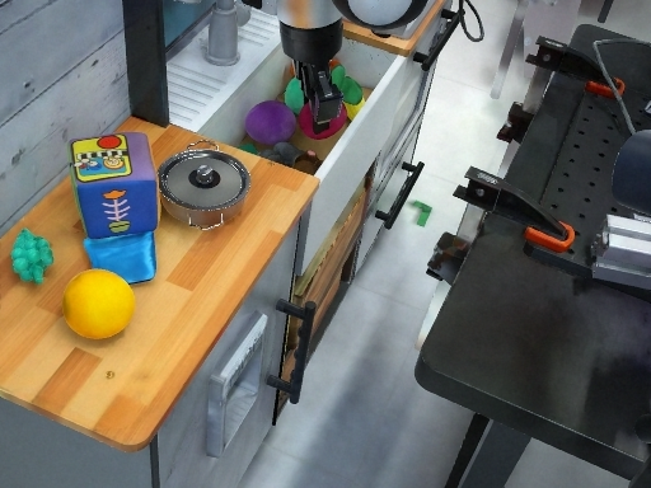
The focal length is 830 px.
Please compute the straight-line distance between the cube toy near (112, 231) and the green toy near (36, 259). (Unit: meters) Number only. 0.086
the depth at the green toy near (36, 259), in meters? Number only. 0.781
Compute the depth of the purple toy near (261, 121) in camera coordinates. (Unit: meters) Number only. 1.118
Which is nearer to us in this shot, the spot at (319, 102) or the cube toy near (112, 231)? cube toy near (112, 231)
